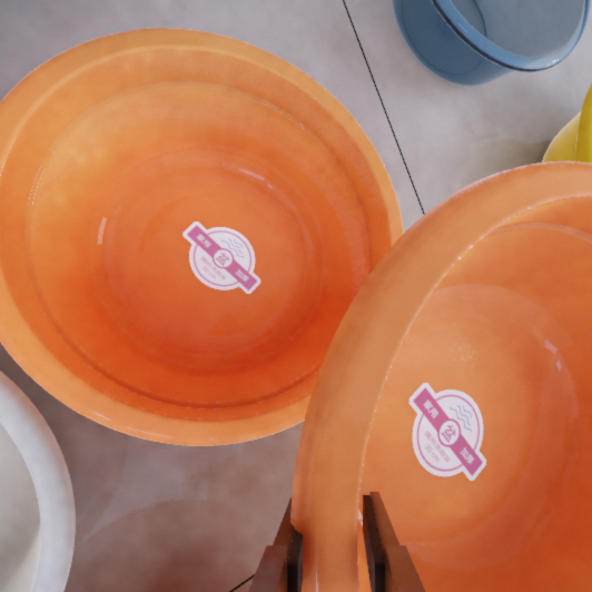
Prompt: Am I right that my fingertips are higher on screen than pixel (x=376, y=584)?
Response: Yes.

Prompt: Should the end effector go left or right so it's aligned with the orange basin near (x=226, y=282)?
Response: Left.

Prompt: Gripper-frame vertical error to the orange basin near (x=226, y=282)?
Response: 4.9 in up.

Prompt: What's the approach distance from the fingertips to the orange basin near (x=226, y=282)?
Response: About 8.6 in.

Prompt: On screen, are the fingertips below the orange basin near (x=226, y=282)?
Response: Yes.

